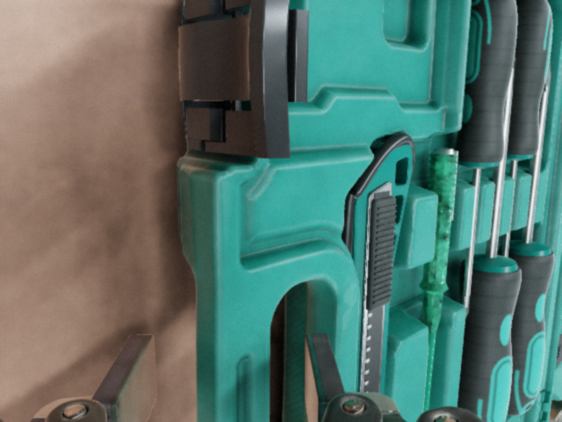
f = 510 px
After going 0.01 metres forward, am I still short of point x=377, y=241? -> Yes
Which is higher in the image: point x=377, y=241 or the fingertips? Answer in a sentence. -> In the image, point x=377, y=241 appears higher than the fingertips.
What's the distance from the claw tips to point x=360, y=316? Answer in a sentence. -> Right now, point x=360, y=316 is 0.055 metres from the gripper tips.
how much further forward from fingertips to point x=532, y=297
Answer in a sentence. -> Along where the gripper points, the separation between its tips and point x=532, y=297 is 0.114 metres.
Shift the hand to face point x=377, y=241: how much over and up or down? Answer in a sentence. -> For a straight-on approach to point x=377, y=241, shift the end effector 0.051 metres to the right and 0.029 metres up.
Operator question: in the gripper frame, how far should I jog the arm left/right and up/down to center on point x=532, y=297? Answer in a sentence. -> The alignment correction needed for point x=532, y=297 in gripper coordinates is 0.156 metres to the right and 0.026 metres down.
